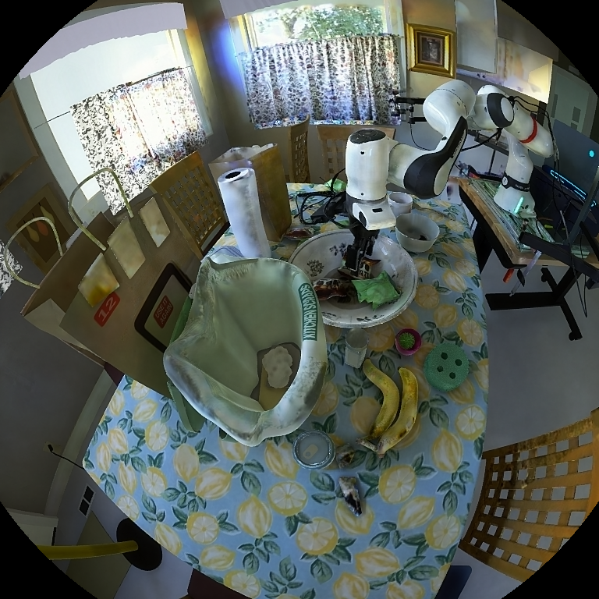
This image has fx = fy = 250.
For the chair @ (490,484) versus the paper bag @ (101,296), the deeper object is the chair.
Ranking the paper towel roll @ (231,186) and the white bowl @ (423,225) by depth, the farther comes out as the white bowl.
From where the picture was taken, the compost bucket @ (230,356) is about 40.5 centimeters away.
Of the spot at (97,301) and the spot at (167,324), the lower depth value goes to the spot at (97,301).
